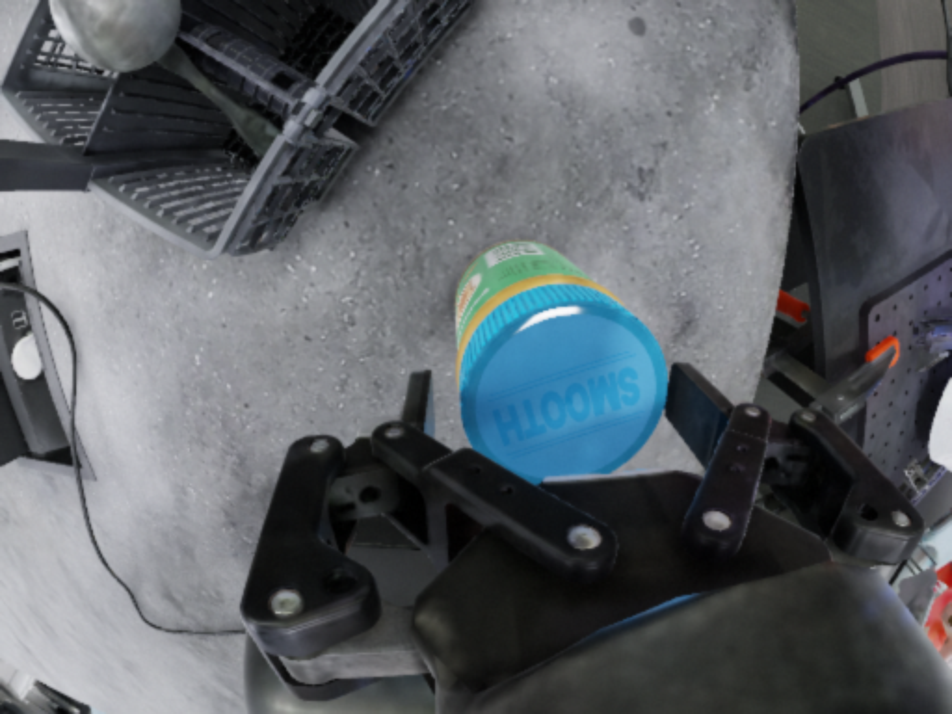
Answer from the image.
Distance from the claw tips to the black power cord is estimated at 43.6 centimeters.
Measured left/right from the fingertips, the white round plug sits 41.6 centimeters to the left.
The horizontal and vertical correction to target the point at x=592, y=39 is 4.2 centimeters to the right and 15.5 centimeters up.
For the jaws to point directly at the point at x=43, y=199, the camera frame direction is up.
